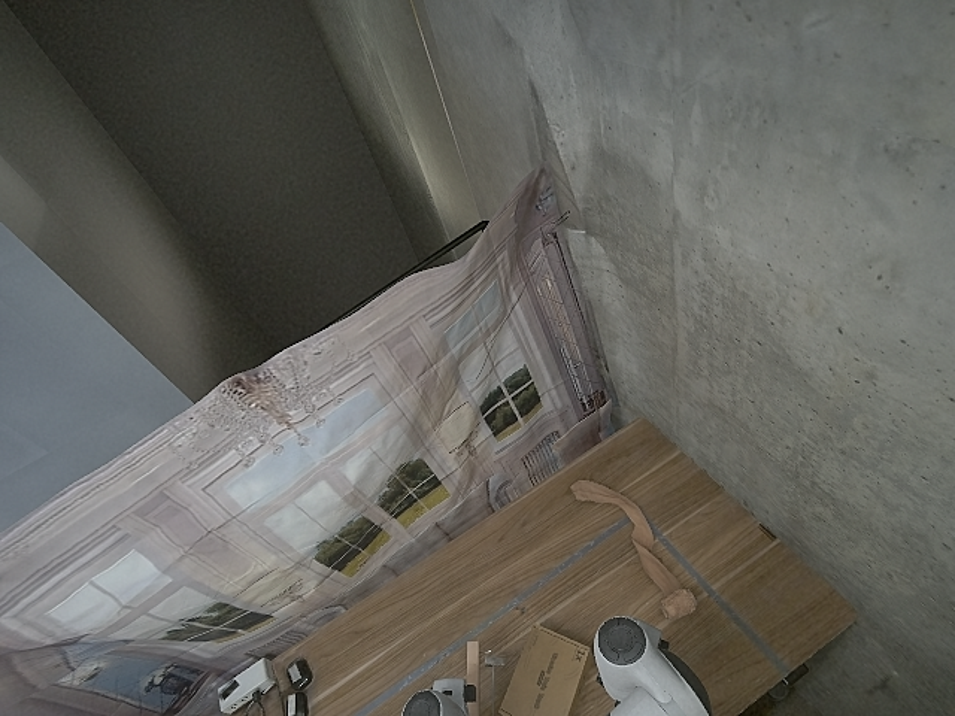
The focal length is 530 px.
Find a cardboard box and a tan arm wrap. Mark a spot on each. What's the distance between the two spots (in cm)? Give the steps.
Cardboard box: pixel (536, 682), depth: about 122.9 cm
Tan arm wrap: pixel (676, 595), depth: about 128.4 cm
Difference across the image: about 38.8 cm
Depth difference = 128.4 - 122.9 = 5.5 cm
Distance = sqrt(difference across the image^2 + depth difference^2) = sqrt(38.8^2 + 5.5^2) = 39.2 cm
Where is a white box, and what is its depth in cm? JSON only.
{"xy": [249, 689], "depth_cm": 142.2}
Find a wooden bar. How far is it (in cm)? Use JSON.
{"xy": [472, 663], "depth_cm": 124.2}
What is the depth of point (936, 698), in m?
1.138
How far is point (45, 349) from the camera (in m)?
1.423
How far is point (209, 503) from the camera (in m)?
1.038
